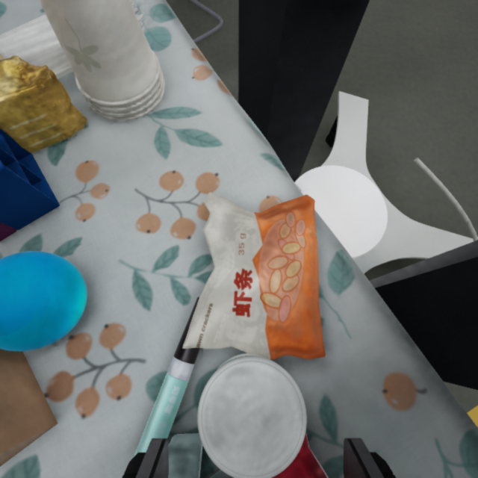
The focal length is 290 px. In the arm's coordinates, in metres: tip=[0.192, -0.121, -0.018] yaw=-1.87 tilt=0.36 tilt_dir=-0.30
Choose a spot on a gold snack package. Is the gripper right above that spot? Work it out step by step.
Gold snack package: at (45, 101)
Where the gripper would land: (253, 433)
Offset right in the image ≈ -0.158 m
Offset up in the image ≈ 0.220 m
Image right, in the arm's axes = (cos(yaw), sin(yaw)) = (cos(-1.87), sin(-1.87)) = (-0.295, -0.956)
Image up, in the arm's axes = (-sin(yaw), cos(yaw)) = (0.956, -0.295)
Move = offset right × image right + offset up × image up = -0.158 × (-0.295, -0.956) + 0.220 × (0.956, -0.295) = (0.257, 0.086) m
Target = tip + move = (0.192, -0.121) + (0.257, 0.086) = (0.449, -0.035) m
Distance to move = √(0.257² + 0.086²) = 0.271 m
Lined up (within 0.02 m)? 0.271 ≥ 0.02, so no
